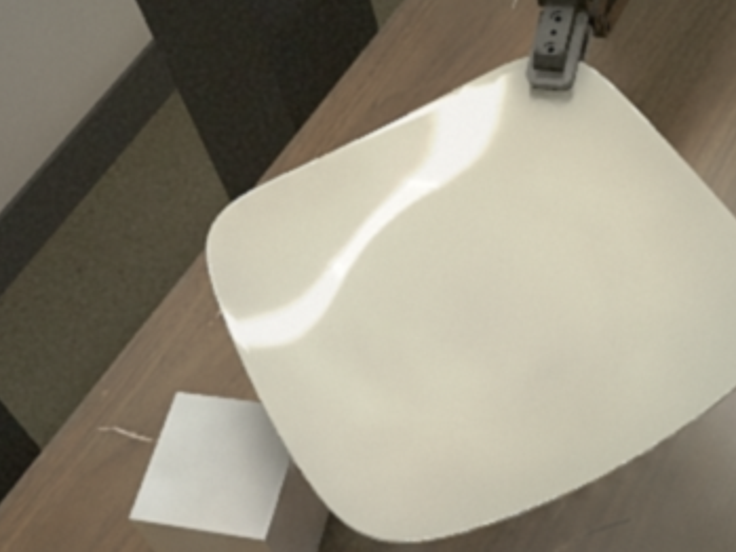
The spot at <376, 272> lies at roughly 62.5 centimetres from the camera.
Measured from the camera, the white cube at <239, 508> is 60.7 centimetres away.
The white plate at <429, 251> is at a depth of 62.7 centimetres.
As the crow flies, the white cube at <239, 508> to the spot at <705, 211> is 23.8 centimetres.
The range from the camera to the spot at <178, 531> is 61.3 centimetres.
The distance from the spot at <498, 249> to the white plate at <429, 251> is 3.2 centimetres.
